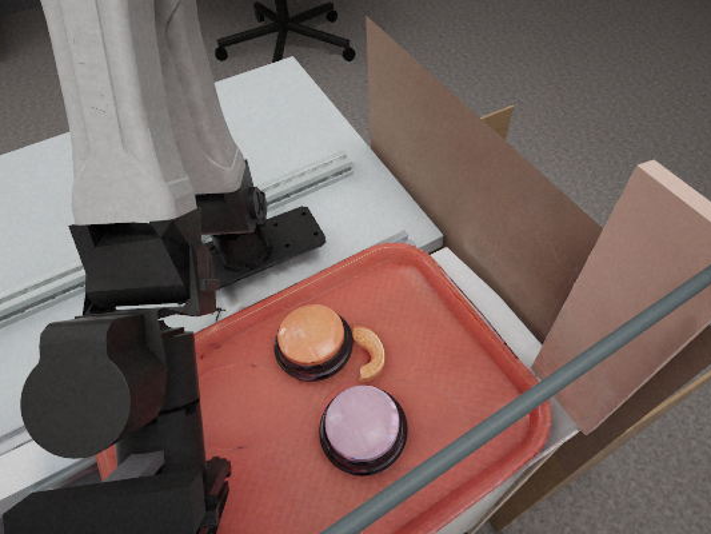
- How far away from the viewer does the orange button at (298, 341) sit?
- About 50.8 cm
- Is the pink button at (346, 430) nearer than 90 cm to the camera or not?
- Yes
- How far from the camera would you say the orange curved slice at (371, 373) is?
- About 51.1 cm
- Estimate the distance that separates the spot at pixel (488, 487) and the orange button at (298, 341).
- About 23.1 cm
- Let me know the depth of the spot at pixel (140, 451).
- About 31.9 cm
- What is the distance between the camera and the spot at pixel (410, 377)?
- About 51.9 cm
